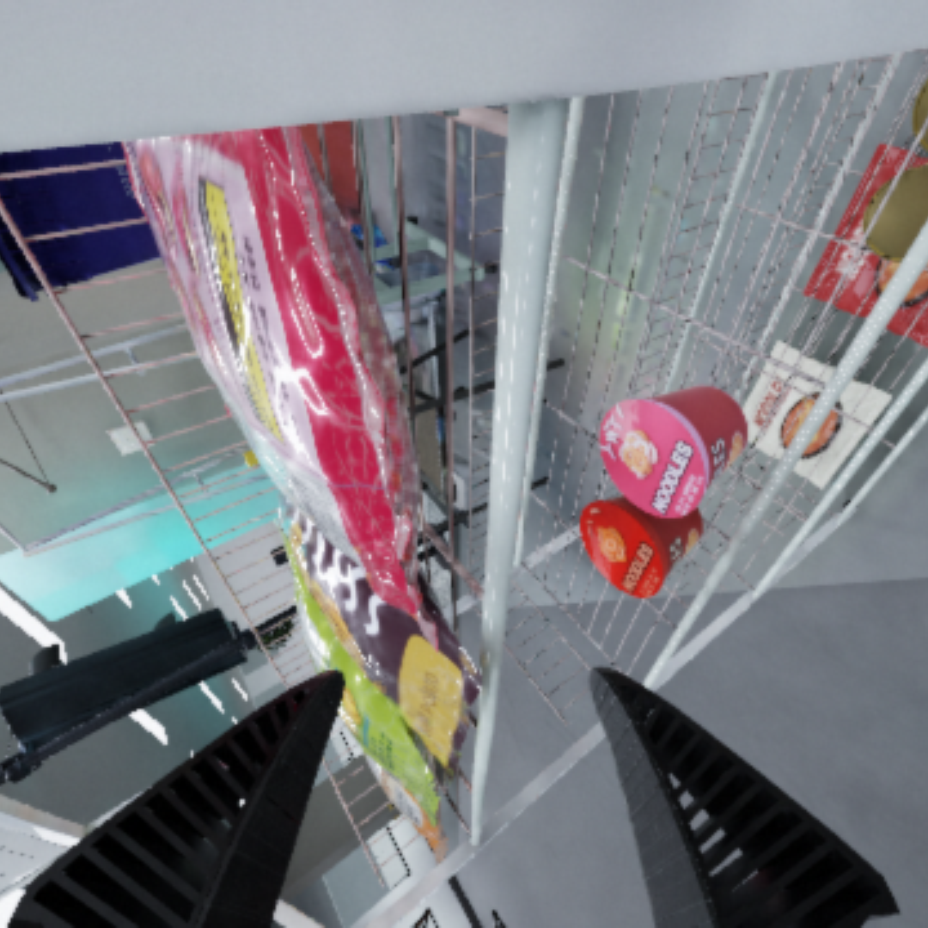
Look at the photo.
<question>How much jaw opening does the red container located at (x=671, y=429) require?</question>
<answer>4.1in</answer>
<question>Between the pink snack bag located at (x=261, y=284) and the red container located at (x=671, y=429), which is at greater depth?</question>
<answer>The red container</answer>
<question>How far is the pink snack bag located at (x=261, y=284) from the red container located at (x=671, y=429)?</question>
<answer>11.2in</answer>
